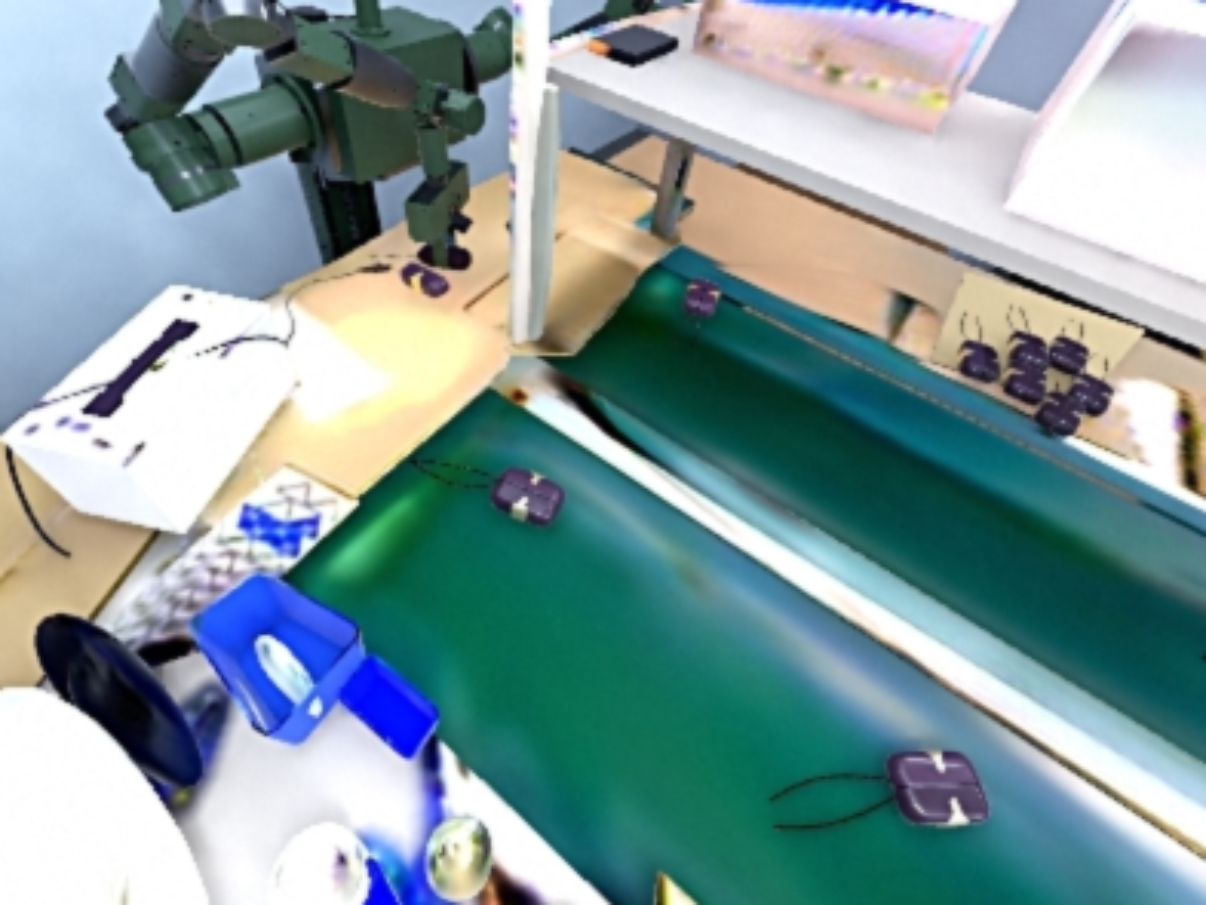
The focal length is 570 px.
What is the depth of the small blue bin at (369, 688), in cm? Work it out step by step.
Real span ≈ 10.6 cm
Edge pixels: (353, 673), (426, 738)
Span in pixels = √((426 - 353)² + (738 - 673)²) = 98 px
Distance from the camera = focal length · real span / span in pixels = 570 · 10.6 / 98 = 61.7 cm
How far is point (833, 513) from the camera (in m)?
0.891
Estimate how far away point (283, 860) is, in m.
0.446
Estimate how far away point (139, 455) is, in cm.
59.4
